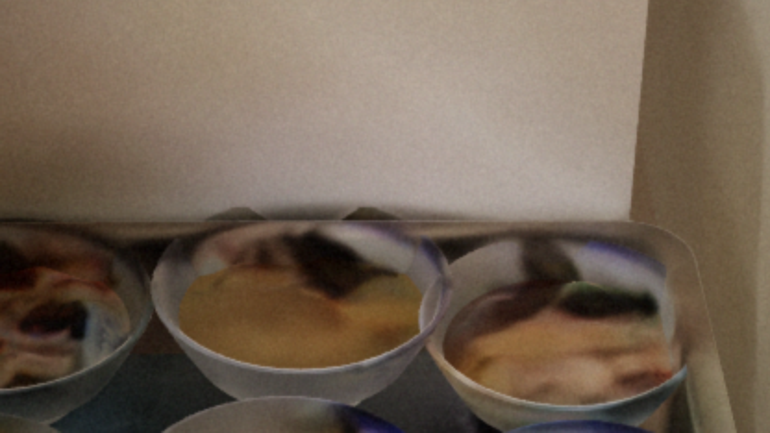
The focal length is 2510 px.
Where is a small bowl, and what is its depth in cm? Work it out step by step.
Pixel: (328, 326)
Opposite edges: (165, 324), (442, 320)
Span in pixels = √((442 − 165)² + (324 − 320)²) = 277 px
Real span ≈ 11.9 cm
Distance = focal length × real span ÷ span in pixels = 2510 × 11.9 ÷ 277 = 107.8 cm
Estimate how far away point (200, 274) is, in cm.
113.6
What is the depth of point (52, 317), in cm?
109.9
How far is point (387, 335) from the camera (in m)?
1.10
